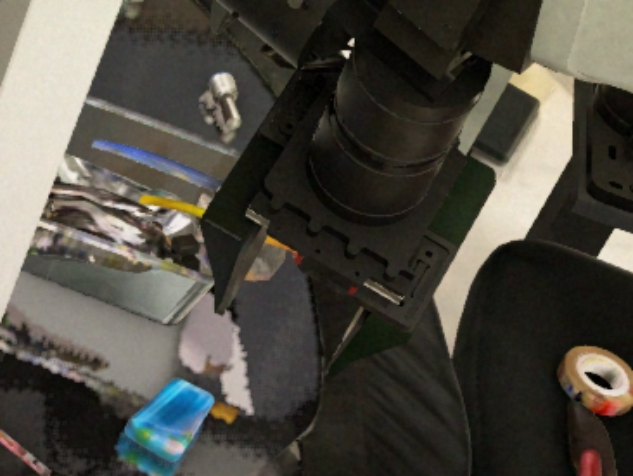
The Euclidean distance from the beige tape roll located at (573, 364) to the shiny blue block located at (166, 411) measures 31 cm.
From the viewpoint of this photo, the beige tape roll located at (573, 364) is 135 cm away.
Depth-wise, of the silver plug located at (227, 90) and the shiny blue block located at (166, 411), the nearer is the shiny blue block.
